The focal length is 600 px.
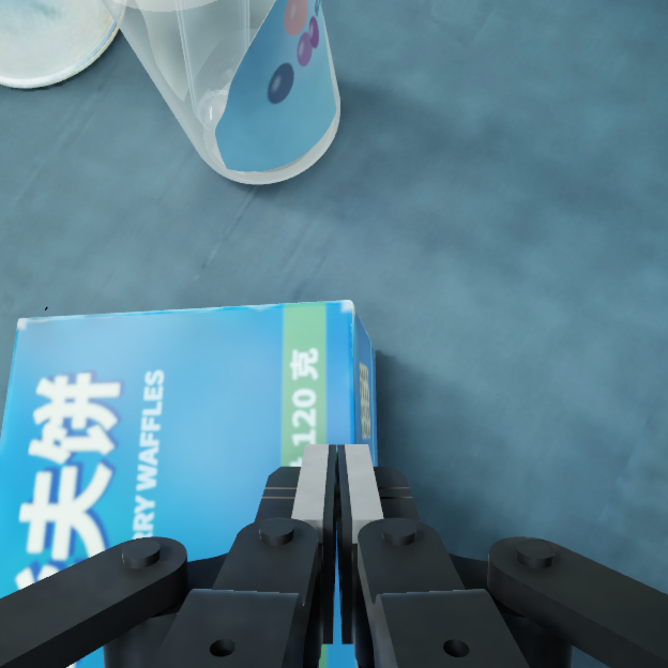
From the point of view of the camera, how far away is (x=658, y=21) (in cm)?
22.2

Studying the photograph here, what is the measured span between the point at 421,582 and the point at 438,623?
1.6 centimetres

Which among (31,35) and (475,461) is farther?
(31,35)

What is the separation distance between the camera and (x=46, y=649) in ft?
0.22

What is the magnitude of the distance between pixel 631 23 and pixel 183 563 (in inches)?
9.52

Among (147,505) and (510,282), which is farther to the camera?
(510,282)

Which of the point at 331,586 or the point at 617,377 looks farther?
the point at 617,377

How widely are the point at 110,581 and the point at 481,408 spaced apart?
0.14 meters

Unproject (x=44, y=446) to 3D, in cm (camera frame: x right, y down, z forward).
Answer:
(-7.5, 2.9, 15.7)

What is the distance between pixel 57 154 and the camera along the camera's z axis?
244 mm

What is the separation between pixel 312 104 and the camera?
0.625ft

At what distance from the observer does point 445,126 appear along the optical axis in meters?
0.22

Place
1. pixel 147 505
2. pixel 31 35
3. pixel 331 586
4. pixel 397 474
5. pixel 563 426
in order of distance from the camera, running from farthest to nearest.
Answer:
pixel 31 35 → pixel 563 426 → pixel 147 505 → pixel 397 474 → pixel 331 586

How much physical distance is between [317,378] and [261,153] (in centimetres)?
8.8

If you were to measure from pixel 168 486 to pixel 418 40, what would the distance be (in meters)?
0.19

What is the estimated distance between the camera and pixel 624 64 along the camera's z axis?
219 mm

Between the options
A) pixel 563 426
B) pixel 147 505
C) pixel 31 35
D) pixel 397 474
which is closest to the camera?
pixel 397 474

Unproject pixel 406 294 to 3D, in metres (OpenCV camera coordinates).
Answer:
(0.025, -0.013, 0.207)

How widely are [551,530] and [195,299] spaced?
0.14 m

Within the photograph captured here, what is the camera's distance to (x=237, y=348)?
0.15 metres

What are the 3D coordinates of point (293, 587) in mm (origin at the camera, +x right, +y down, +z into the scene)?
(-5, 32, 76)

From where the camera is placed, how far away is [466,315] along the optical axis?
0.663 ft

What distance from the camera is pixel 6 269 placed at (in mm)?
232
